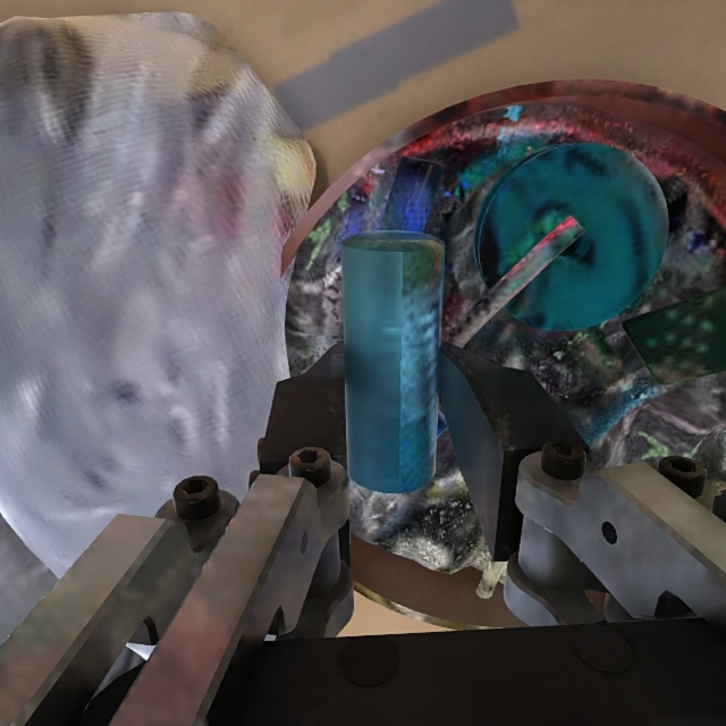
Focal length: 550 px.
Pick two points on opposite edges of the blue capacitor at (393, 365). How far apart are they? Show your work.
Real span ≈ 6.2 cm
Endpoints: (393, 230), (393, 493)
Apparent span = 493 - 230 = 263 px
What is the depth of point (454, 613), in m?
0.172
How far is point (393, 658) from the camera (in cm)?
4.4
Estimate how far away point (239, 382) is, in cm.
11.7
